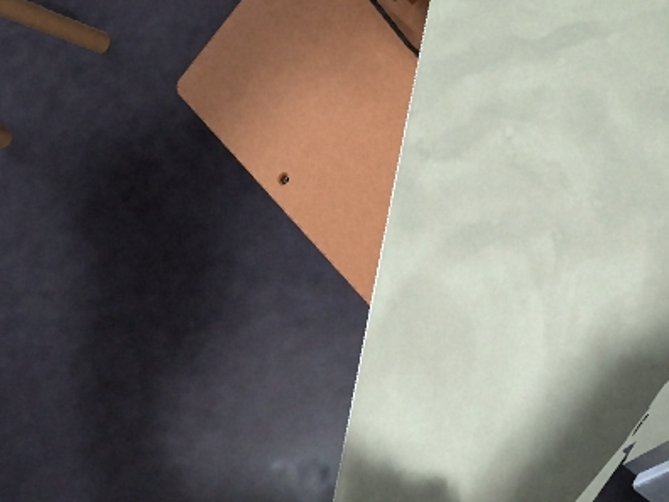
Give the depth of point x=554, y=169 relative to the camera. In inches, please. Its depth is about 8.5 in.
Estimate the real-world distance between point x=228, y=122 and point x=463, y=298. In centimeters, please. It's about 61.8 cm.
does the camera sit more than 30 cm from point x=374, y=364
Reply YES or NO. NO
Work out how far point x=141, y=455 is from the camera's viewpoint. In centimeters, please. 120.8 cm.
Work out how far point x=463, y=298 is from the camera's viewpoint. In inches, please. 8.9 in from the camera.
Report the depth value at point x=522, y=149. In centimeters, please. I'd estimate 22.1 cm.
